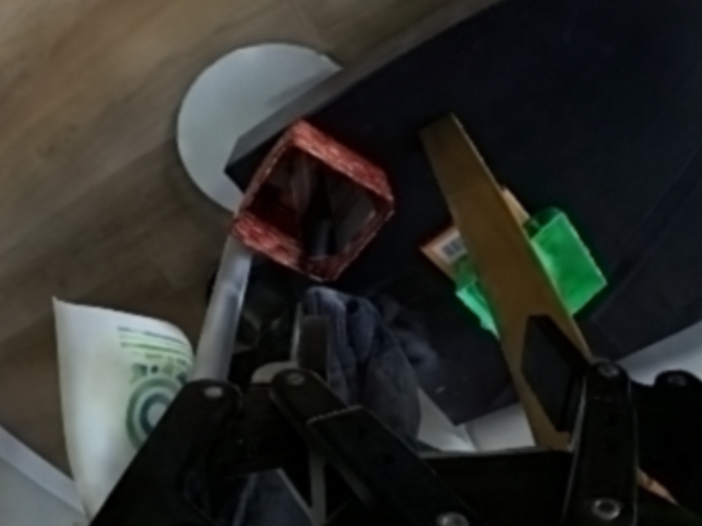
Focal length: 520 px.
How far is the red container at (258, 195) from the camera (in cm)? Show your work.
True size ≈ 14.3 cm
Edge pixels: (280, 263), (350, 149)
Size in pixels = √((350 - 280)² + (263 - 149)²) = 134 px
Depth = focal length · true size / size in pixels = 520 · 14.3 / 134 = 55.5 cm
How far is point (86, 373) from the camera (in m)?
0.412
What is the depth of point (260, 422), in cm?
11.3
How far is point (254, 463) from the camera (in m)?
0.116
